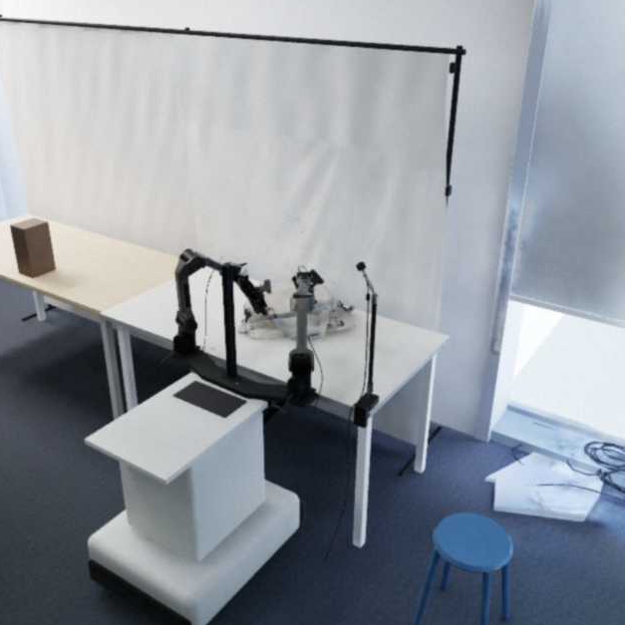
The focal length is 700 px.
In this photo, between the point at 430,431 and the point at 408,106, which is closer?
the point at 408,106

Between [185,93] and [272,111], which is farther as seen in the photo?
[185,93]

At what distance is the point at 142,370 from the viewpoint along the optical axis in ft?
14.20

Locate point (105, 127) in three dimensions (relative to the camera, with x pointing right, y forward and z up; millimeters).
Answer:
(-1197, 4023, 1070)

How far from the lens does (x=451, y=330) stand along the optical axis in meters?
3.58

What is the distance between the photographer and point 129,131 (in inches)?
154.67

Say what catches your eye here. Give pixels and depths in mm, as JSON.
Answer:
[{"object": "stool", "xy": [479, 546], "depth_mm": 2433}, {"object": "carton", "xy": [29, 248], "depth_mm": 3652}]

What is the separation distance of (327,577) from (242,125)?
2.14m

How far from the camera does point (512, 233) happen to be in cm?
319.6

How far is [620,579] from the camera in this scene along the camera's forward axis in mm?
2870

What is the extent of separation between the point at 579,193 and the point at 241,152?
161.8cm

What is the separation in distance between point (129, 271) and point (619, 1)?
264.7cm

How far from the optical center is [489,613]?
2712 millimetres

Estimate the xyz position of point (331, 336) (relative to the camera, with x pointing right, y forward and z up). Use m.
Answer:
(0.086, 3.162, -0.108)

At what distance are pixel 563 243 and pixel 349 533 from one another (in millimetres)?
1600

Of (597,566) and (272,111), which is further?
(272,111)

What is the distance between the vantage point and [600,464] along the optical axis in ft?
11.32

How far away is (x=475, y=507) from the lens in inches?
127.80
